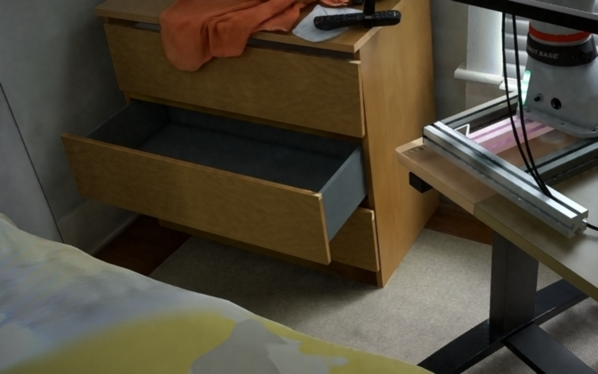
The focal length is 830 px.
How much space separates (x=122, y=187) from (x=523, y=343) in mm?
1124

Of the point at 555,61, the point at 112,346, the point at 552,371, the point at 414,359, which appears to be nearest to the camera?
the point at 112,346

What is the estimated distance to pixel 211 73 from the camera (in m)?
2.241

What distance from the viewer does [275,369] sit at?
1.226 m

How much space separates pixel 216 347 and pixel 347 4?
3.861ft

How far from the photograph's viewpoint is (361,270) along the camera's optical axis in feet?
7.840

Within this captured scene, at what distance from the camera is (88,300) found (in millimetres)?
1389

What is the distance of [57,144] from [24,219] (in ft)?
0.956

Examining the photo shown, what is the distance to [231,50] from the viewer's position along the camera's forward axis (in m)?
2.119

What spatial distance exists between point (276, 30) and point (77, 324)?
0.975m

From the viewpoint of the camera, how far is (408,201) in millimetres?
2448

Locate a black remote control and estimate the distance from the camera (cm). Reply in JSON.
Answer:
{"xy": [329, 24], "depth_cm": 201.3}

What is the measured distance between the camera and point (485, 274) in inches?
94.35

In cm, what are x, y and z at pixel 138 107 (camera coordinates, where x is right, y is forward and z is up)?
(-48.4, 249.5, 24.0)

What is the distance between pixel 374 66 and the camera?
6.825ft

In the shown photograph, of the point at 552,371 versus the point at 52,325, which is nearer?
the point at 52,325

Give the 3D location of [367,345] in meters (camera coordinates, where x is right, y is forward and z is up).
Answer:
(0.182, 2.197, -0.420)

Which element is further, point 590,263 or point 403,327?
point 403,327
